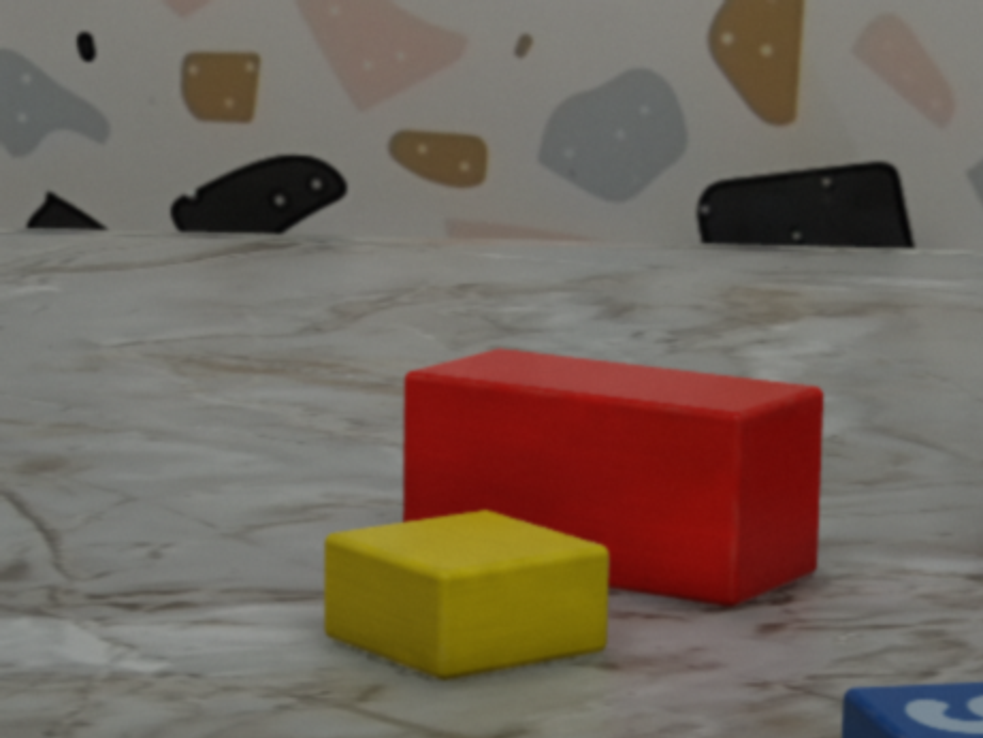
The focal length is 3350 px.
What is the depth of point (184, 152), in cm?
89.3
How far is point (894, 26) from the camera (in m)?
0.882
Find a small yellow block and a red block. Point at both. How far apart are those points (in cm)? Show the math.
Small yellow block: pixel (553, 587), depth ≈ 45.3 cm
Red block: pixel (670, 472), depth ≈ 48.7 cm
Gap across the image ≈ 2.4 cm
Depth gap = 48.7 - 45.3 = 3.4 cm
Straight-line distance = √(gap across the image² + depth gap²) = √(2.4² + 3.4²) = 4.2 cm
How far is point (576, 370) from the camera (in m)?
0.512
